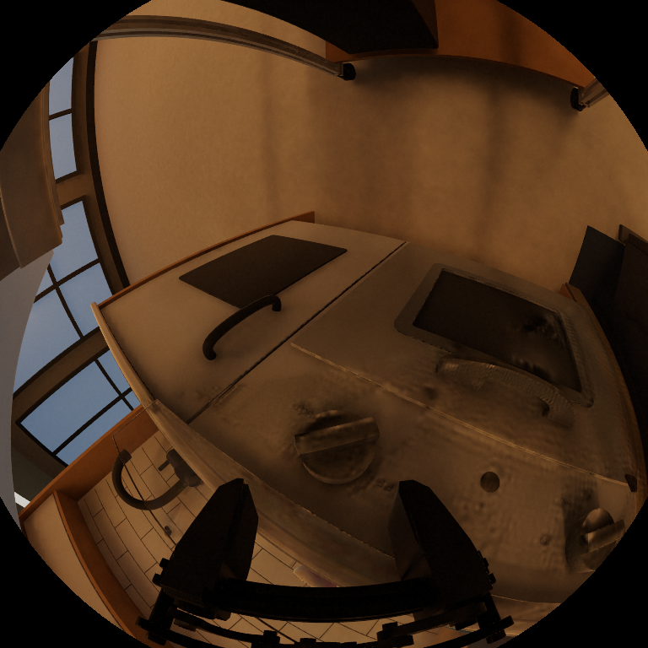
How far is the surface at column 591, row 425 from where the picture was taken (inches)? Roughly 4.3in.
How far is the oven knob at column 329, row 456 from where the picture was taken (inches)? Roughly 4.5in.
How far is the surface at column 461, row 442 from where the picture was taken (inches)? Roughly 5.0in.
